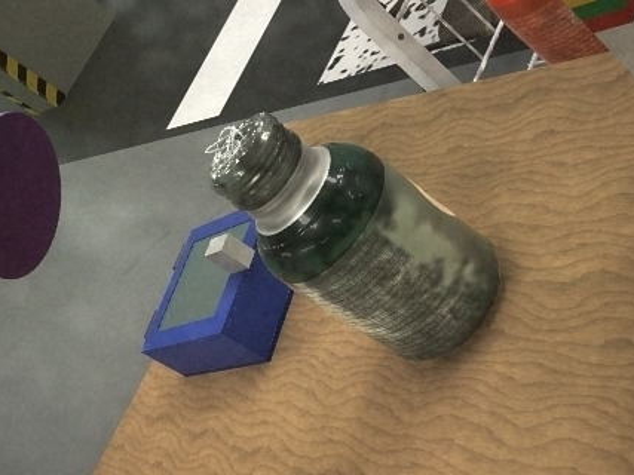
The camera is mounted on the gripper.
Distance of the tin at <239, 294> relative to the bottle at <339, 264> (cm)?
16.7
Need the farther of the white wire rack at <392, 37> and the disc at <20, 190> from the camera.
white wire rack
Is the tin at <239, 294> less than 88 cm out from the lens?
Yep.
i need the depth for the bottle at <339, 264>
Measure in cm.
34.8
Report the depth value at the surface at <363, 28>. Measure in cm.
55.0
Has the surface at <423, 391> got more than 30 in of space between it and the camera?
Nope.
